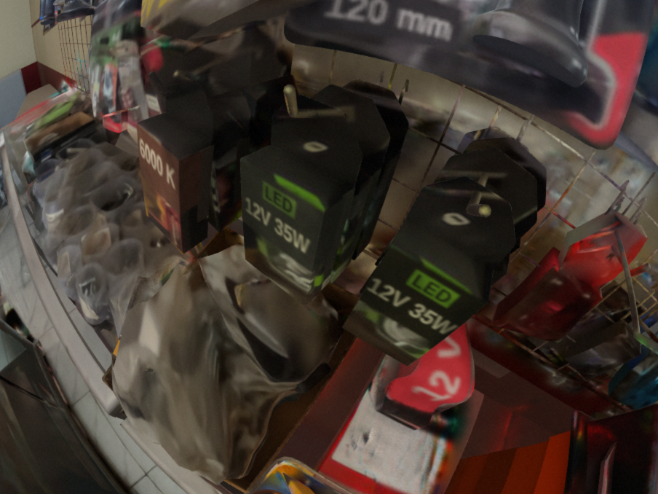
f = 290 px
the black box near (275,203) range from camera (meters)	0.149
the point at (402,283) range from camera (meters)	0.132
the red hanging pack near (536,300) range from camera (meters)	0.191
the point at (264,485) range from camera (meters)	0.232
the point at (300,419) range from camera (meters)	0.228
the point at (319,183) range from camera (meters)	0.143
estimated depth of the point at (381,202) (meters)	0.210
